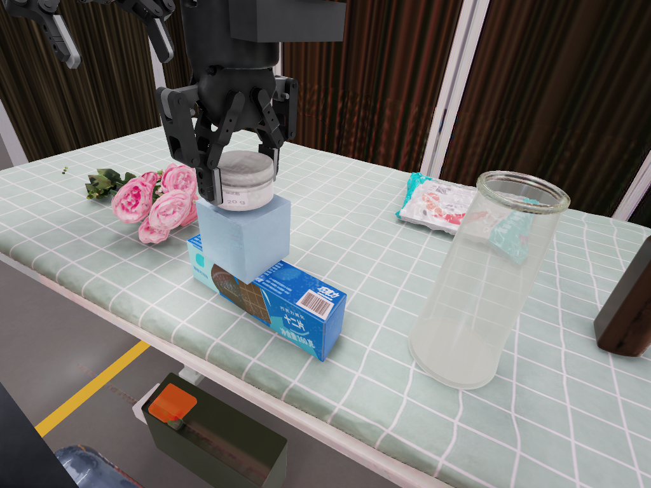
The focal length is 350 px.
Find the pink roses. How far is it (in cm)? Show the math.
Location: (139, 202)
Edges: (140, 175), (146, 243)
Apparent span = sqrt((146 - 140)**2 + (243 - 175)**2) = 68 px
Physical span ~ 9.6 cm
Depth = focal length * physical span / apparent span = 350 * 9.6 / 68 = 49.4 cm
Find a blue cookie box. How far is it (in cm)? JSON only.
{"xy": [295, 300], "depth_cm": 35.5}
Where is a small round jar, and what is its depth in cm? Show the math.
Location: (257, 196)
Edges: (223, 198), (273, 192)
Apparent span = sqrt((273 - 223)**2 + (198 - 192)**2) = 50 px
Physical span ~ 5.0 cm
Depth = focal length * physical span / apparent span = 350 * 5.0 / 50 = 35.0 cm
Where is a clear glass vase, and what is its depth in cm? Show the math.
Location: (470, 330)
Edges: (439, 381), (530, 175)
Apparent span = sqrt((530 - 439)**2 + (381 - 175)**2) = 225 px
Physical span ~ 21.4 cm
Depth = focal length * physical span / apparent span = 350 * 21.4 / 225 = 33.3 cm
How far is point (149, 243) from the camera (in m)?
0.513
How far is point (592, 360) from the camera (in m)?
0.400
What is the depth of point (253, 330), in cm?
39.6
